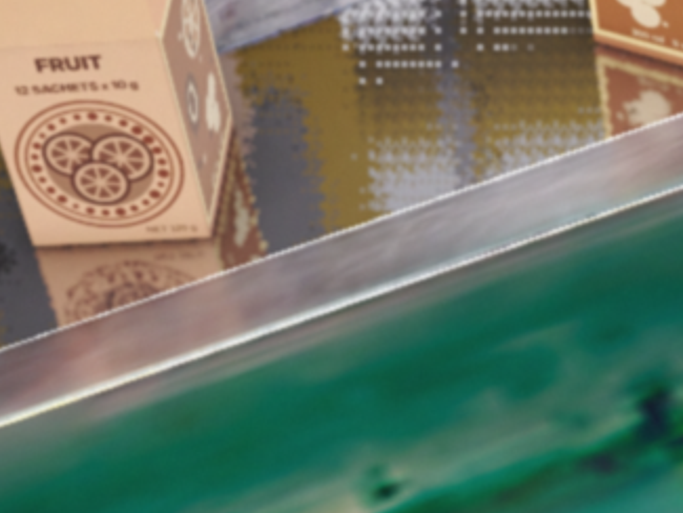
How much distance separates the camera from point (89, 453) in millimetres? About 972 mm.
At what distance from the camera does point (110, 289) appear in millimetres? Its depth is about 1035 mm.
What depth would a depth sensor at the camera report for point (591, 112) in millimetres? The depth is 1065 mm.
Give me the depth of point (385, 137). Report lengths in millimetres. Depth: 1074 mm.
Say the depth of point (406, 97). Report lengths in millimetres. Somewhere near 1090 mm.
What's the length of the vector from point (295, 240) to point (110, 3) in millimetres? Somewhere around 132 mm.
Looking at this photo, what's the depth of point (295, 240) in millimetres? About 1038 mm from the camera.
